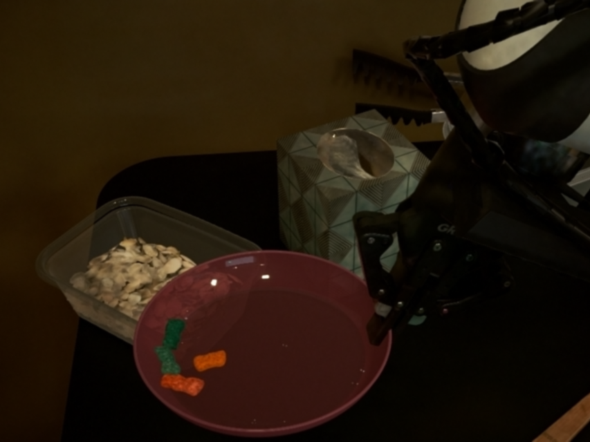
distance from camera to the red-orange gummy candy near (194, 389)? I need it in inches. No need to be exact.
24
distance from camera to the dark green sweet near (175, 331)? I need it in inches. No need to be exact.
26
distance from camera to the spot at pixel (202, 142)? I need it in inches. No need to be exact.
42
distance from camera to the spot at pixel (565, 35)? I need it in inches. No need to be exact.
14
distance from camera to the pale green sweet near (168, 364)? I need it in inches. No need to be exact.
25
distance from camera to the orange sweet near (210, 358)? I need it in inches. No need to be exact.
25
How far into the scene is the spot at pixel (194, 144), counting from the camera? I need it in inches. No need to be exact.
42
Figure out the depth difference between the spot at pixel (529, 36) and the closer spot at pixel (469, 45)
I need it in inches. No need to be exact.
2
